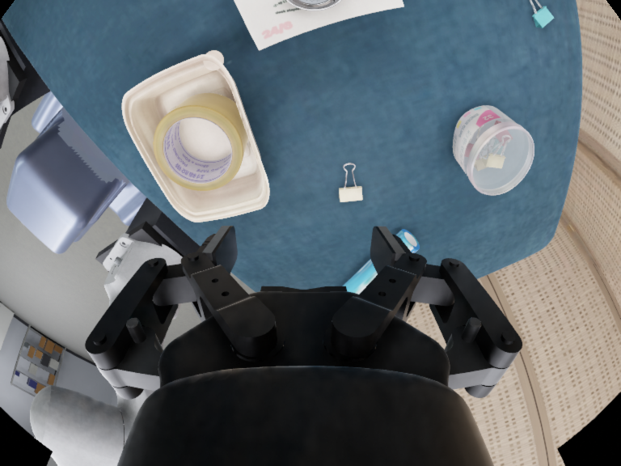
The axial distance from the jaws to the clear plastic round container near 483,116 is 124 mm.
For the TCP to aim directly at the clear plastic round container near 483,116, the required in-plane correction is 209 mm to the right and 96 mm up.
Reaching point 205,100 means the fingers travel 97 mm to the left, 98 mm up and 113 mm forward.
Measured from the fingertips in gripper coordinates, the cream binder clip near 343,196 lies 52 mm to the right, 27 mm down and 192 mm forward.
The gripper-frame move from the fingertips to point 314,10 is 8 mm to the right, 155 mm up and 44 mm forward.
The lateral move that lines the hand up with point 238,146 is 65 mm to the left.
